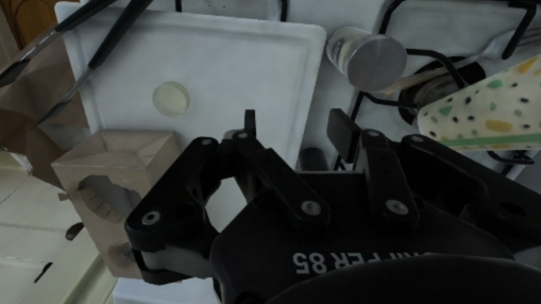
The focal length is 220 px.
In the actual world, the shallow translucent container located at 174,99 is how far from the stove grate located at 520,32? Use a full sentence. The distance from the shallow translucent container located at 174,99 to the stove grate located at 520,32 is 0.355 m.
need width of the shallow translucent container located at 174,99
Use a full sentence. Side to side, the width of the shallow translucent container located at 174,99 is about 0.044 m.
